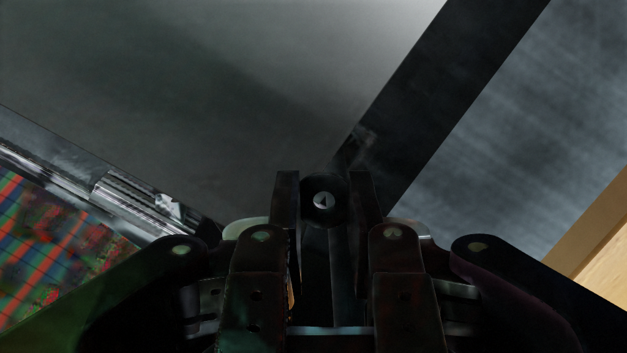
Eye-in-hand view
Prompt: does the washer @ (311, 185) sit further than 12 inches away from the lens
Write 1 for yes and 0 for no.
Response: 0

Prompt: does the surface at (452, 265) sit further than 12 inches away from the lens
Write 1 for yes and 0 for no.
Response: 0

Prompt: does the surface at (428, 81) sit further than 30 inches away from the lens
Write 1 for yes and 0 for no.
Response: 1

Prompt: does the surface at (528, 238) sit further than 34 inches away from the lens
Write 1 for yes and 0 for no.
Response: 1

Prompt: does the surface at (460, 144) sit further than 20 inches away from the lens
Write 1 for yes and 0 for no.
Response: 1

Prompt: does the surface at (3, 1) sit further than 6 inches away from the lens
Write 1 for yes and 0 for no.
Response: 1

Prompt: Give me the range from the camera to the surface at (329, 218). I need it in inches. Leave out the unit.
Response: 7.3

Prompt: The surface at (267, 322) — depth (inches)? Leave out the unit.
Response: 4.0

